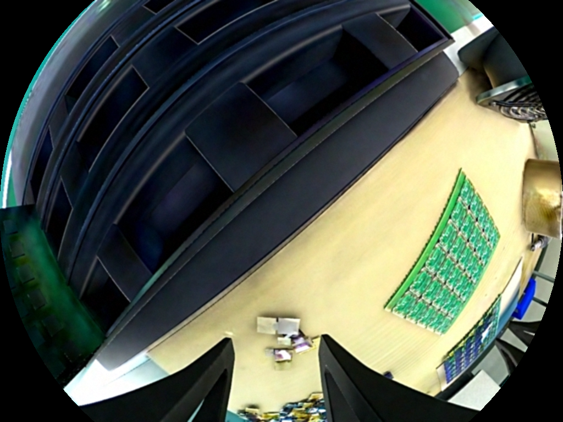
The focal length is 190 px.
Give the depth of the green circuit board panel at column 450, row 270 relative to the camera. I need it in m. 0.102 m
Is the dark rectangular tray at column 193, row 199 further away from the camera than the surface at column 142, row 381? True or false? False
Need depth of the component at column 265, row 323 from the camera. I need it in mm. 102 mm
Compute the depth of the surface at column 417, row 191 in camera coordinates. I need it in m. 0.098 m
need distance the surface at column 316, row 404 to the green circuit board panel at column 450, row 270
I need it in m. 0.165 m
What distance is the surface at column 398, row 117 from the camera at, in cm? 8.4 cm
